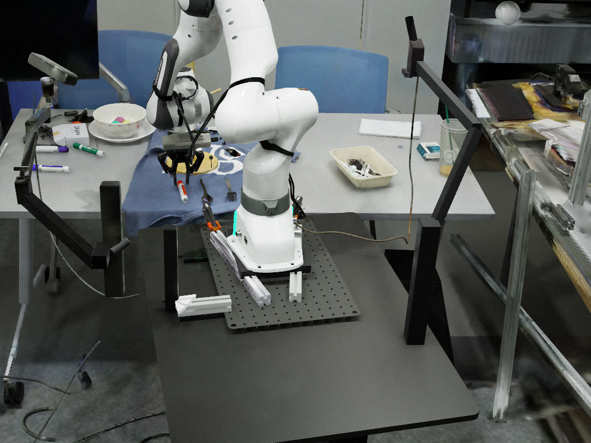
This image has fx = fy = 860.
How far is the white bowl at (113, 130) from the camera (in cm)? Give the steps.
True size ≈ 16.3 cm
Edges: (94, 120), (144, 120)
Size in the image = 144 − 94 = 50 px
Depth = focal length × true size / size in the image = 860 × 16.3 / 50 = 280.4 cm
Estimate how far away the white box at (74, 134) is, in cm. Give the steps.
True size ≈ 11.2 cm
Edges: (53, 136), (88, 134)
Size in the image = √((88 − 53)² + (136 − 134)²) = 35 px
Depth = focal length × true size / size in the image = 860 × 11.2 / 35 = 275.2 cm
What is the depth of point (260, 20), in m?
1.934
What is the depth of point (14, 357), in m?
2.830
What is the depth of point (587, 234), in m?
2.477
